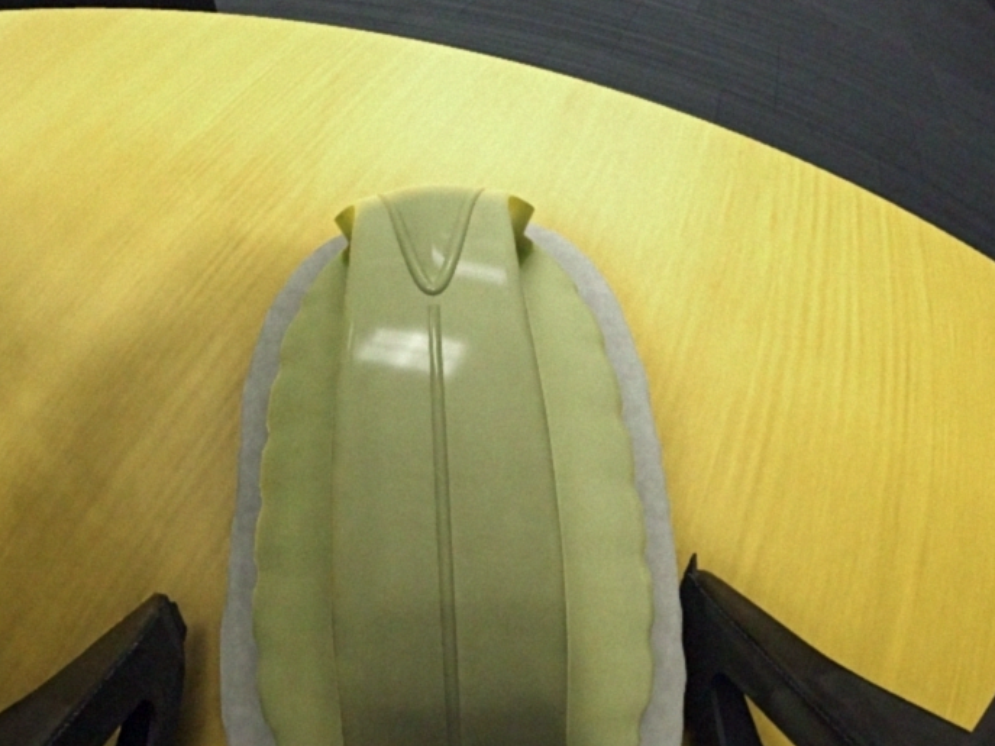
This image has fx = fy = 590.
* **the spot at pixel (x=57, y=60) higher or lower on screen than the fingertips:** higher
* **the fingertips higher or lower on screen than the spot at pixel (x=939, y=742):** higher
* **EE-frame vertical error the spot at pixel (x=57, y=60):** up 4 in
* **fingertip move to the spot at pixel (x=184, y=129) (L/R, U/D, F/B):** left 3 in; up 3 in; forward 6 in
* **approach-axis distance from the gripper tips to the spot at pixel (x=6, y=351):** 3 in
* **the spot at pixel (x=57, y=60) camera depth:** 10 in
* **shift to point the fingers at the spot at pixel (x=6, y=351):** left 5 in; up 1 in
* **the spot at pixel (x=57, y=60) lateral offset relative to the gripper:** left 8 in
